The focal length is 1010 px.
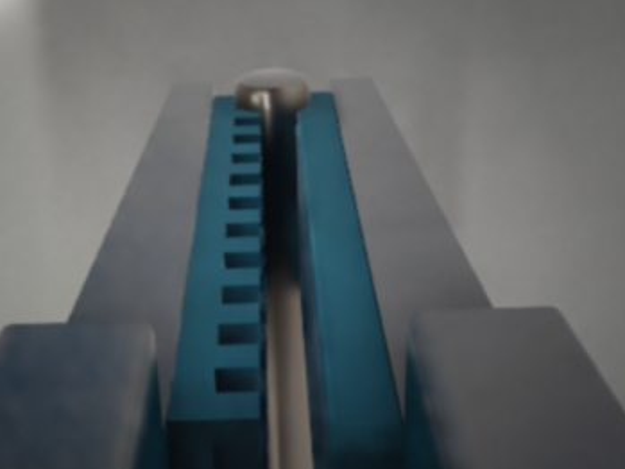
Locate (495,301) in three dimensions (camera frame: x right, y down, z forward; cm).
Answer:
(2.9, 1.1, 16.3)

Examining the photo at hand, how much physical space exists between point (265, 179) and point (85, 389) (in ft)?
0.159

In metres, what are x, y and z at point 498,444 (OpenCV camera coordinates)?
(0.006, 0.006, 0.031)

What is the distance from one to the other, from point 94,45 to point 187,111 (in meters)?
0.071

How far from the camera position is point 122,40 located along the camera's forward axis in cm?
14.4

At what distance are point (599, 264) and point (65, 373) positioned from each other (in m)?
0.137

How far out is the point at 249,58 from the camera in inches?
5.73

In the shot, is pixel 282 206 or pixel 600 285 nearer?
pixel 282 206

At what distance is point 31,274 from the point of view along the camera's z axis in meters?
0.158

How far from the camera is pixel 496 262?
16.0cm

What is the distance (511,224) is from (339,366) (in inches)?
4.58

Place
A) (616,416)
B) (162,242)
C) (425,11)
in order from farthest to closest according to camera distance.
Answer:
(425,11)
(162,242)
(616,416)

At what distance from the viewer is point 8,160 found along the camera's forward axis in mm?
150

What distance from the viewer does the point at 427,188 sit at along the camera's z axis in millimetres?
63

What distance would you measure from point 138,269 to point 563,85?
0.356 ft

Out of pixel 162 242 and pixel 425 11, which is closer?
pixel 162 242

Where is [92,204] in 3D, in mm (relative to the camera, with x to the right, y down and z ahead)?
(-34, -5, 153)

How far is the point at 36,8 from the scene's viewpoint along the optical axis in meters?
0.141

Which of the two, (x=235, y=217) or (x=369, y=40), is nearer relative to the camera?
(x=235, y=217)

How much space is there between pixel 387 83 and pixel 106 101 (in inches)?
1.62

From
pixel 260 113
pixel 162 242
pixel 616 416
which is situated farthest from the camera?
pixel 260 113

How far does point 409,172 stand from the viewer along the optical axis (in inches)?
2.58

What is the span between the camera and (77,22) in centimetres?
14.2
